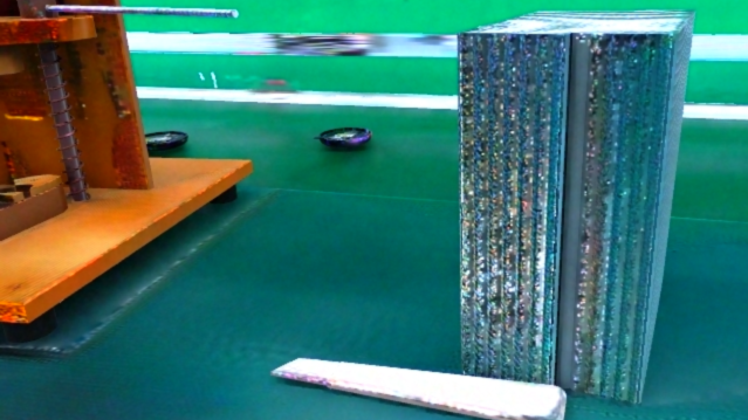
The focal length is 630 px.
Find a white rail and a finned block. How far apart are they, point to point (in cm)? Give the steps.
White rail: pixel (260, 45), depth: about 68.7 cm
Finned block: pixel (583, 111), depth: about 18.3 cm
Offset in the image plane: about 27.4 cm
Depth offset = 68.7 - 18.3 = 50.4 cm
Distance = sqrt(offset in the image plane^2 + depth offset^2) = sqrt(27.4^2 + 50.4^2) = 57.4 cm
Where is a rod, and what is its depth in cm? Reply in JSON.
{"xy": [179, 12], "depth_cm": 25.9}
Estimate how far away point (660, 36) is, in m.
0.17
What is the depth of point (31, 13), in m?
0.30
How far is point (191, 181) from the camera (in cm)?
36.5
